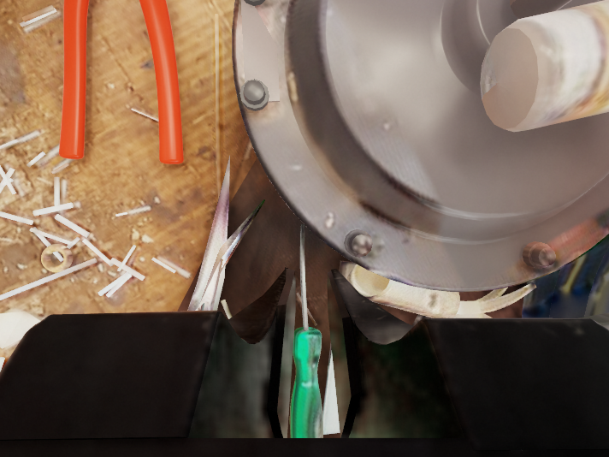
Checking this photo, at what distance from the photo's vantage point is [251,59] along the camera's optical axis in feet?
0.366

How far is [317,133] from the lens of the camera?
0.369ft

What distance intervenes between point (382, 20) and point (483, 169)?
0.191 ft

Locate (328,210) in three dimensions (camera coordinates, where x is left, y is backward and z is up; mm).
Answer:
(-9, -119, 7)

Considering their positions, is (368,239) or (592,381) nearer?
(592,381)

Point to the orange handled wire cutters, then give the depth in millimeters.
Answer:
[165,80], 153 millimeters

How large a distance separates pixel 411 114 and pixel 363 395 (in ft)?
0.275

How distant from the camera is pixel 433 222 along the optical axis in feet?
0.376

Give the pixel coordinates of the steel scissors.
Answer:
[213, 291]

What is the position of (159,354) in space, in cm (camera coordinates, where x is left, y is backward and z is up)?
(1.4, -3.1, -1.2)

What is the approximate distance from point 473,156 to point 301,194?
60mm

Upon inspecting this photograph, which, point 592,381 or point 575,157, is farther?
point 575,157

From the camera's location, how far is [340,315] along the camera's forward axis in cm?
9.0

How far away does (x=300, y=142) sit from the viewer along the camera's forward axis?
0.116 meters

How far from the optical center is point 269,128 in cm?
11.5

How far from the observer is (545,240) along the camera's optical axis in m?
0.126

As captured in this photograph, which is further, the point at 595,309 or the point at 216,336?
the point at 595,309

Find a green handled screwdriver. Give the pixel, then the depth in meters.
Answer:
(310, 340), 0.159 meters

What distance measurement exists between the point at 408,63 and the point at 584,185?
76 mm

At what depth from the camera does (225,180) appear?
0.502 feet

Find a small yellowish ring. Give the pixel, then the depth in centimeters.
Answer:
(51, 265), 15.7 centimeters
